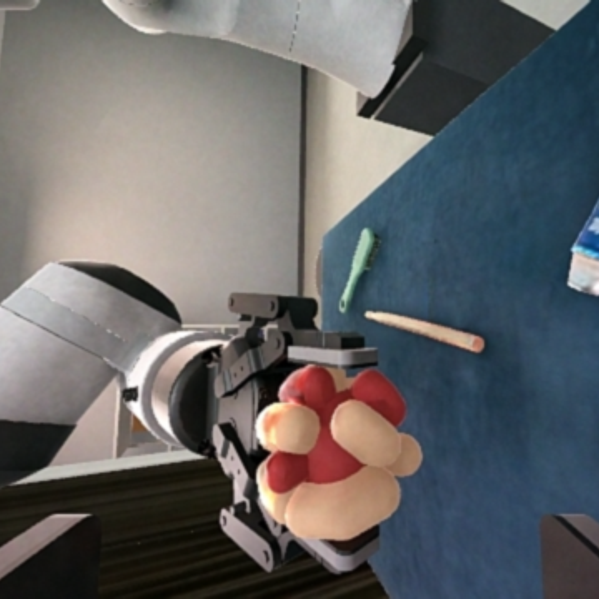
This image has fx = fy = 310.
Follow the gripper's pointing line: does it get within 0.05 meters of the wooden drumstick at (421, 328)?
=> Nope.
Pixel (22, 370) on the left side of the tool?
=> Yep.
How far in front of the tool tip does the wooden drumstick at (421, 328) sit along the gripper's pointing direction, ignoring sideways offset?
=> 29.3 centimeters.
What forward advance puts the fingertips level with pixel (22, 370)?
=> 14.5 centimeters.
